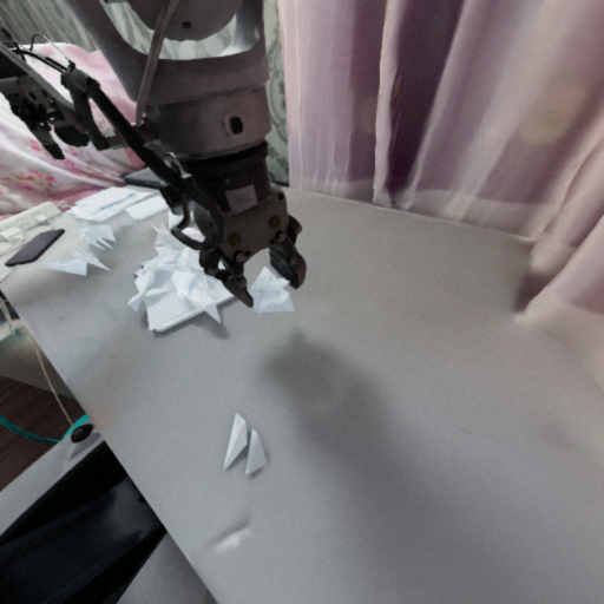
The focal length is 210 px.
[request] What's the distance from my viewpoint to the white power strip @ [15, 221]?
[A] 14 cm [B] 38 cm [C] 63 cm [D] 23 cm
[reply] C
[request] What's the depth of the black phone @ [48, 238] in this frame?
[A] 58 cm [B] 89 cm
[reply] A
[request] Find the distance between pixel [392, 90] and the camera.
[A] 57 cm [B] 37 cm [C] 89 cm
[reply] B
